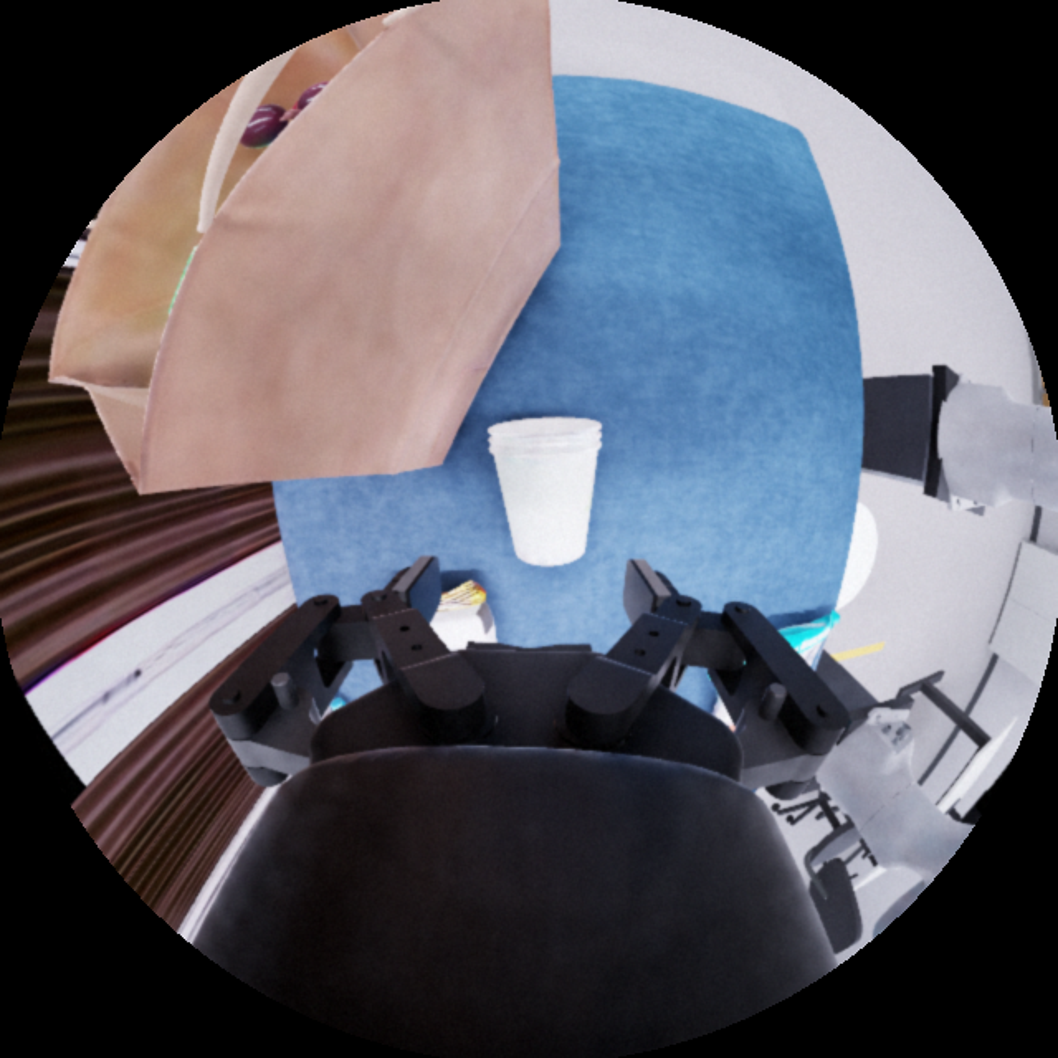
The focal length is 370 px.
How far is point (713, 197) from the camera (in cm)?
21.3
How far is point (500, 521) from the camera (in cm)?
30.1
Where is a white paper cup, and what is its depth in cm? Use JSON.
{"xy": [557, 531], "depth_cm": 24.0}
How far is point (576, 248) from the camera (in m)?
0.239
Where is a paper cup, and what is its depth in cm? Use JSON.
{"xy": [539, 435], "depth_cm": 20.7}
